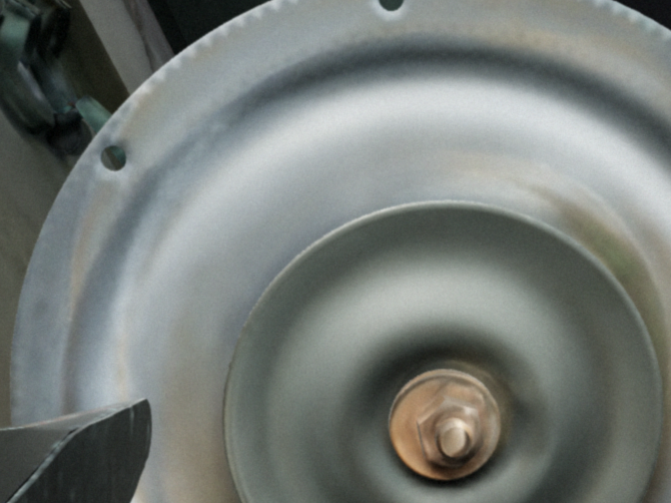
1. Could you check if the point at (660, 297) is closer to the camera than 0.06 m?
no
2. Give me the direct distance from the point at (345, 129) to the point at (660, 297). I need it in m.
roughly 0.058 m
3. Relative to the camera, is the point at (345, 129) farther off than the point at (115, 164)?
no
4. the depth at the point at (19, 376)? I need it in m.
roughly 0.139 m
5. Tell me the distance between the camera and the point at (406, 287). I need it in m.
roughly 0.130 m
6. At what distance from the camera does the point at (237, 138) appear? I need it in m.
roughly 0.138 m
